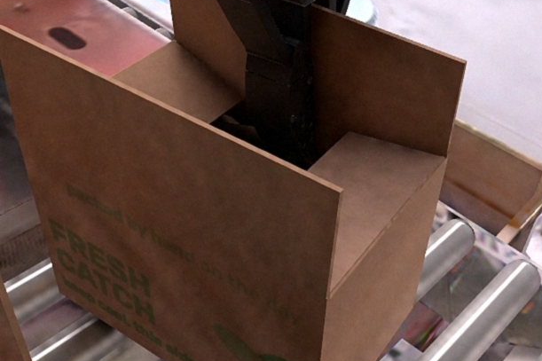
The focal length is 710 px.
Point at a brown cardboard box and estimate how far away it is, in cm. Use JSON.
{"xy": [317, 283], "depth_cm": 26.9}
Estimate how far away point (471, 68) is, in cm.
174.1
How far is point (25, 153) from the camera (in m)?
0.343
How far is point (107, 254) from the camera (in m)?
0.352
